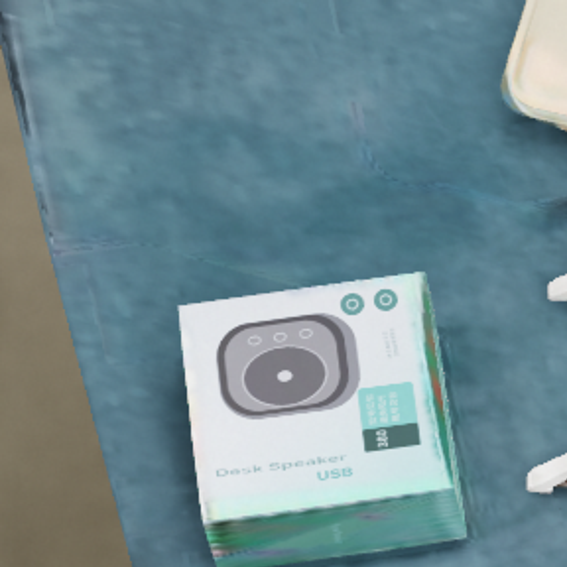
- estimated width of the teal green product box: 0.2 m.
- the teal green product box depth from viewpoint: 4.1 m.
